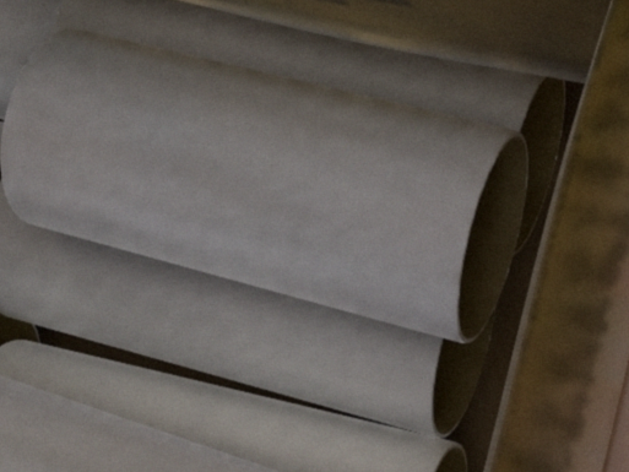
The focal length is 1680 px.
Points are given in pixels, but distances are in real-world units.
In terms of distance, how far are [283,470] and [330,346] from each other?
28 mm

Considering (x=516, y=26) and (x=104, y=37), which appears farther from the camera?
(x=104, y=37)

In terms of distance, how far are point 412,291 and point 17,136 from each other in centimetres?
8.8

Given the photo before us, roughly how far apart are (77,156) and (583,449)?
16.6 centimetres

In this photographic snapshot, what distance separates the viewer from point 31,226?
37.9 cm

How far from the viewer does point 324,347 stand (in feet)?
1.172

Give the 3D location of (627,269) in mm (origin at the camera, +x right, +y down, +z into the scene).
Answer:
(37, 4, 198)

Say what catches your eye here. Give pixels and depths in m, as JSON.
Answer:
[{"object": "white paper tube", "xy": [229, 145], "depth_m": 0.327}]

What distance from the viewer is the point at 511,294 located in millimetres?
394

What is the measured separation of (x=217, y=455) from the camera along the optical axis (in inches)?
13.16

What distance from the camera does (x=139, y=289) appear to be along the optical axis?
0.371m

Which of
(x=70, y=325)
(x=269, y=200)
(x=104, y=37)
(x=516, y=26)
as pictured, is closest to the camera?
(x=516, y=26)

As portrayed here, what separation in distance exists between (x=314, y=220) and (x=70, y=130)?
5.5 cm

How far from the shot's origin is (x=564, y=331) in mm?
199

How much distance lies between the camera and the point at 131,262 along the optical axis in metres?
0.371

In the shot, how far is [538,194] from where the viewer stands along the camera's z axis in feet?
1.288

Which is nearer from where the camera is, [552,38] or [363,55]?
[552,38]

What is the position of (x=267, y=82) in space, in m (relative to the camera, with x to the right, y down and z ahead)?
(-0.009, -0.031, 0.337)
